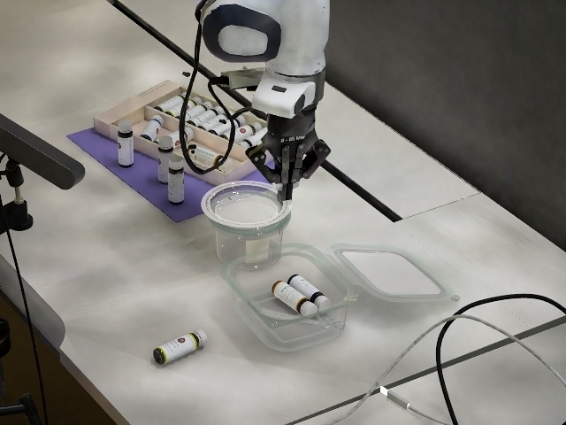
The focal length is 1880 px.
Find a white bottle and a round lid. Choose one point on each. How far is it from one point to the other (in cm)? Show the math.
White bottle: pixel (122, 144), depth ≈ 300.9 cm
Round lid: pixel (252, 207), depth ≈ 279.2 cm
Offset in the image plane ≈ 23.4 cm
Depth offset = 300.9 - 279.2 = 21.7 cm
Straight-line distance = √(offset in the image plane² + depth offset²) = √(23.4² + 21.7²) = 31.9 cm
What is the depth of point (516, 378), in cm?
257.8
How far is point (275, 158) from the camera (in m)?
2.755
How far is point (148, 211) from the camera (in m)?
2.925
